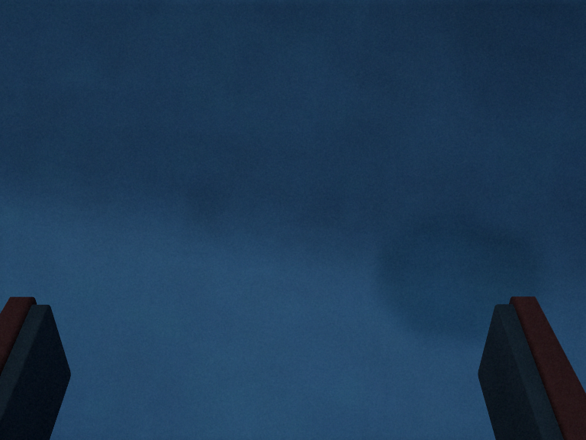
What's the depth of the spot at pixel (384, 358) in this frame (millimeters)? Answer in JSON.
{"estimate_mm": 573}
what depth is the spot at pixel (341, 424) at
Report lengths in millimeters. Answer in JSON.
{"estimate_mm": 569}
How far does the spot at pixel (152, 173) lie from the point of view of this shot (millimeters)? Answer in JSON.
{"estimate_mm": 605}
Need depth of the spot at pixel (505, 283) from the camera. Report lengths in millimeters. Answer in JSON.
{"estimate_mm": 575}
